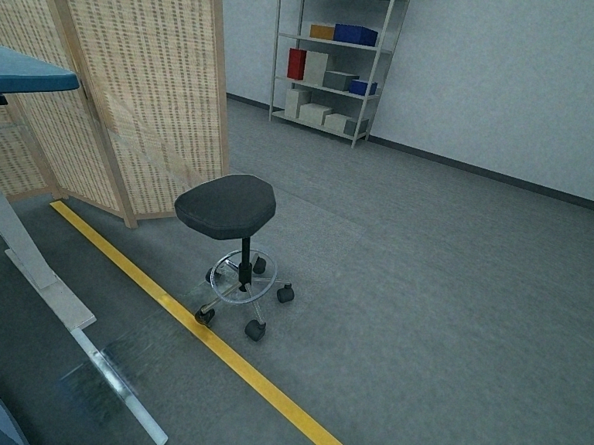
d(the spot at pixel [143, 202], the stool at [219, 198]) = 72.3 centimetres
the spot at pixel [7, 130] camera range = 111.0 centimetres
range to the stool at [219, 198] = 70.5 centimetres
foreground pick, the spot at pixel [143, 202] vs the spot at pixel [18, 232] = the spot at pixel [18, 232]
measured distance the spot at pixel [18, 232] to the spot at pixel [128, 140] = 48.4 centimetres
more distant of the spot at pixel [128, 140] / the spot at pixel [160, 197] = the spot at pixel [160, 197]
